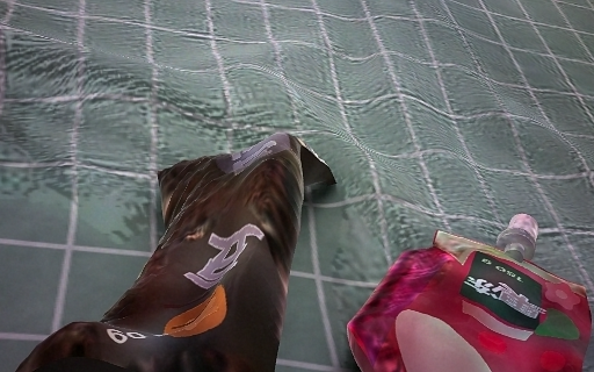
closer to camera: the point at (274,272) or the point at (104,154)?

the point at (274,272)

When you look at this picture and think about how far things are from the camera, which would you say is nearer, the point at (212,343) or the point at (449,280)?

the point at (212,343)

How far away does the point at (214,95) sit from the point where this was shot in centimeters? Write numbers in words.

forty-two centimetres

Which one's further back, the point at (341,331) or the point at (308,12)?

the point at (308,12)

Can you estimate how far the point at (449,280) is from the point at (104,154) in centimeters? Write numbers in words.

seventeen centimetres

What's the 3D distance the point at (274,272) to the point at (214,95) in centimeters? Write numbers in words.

sixteen centimetres

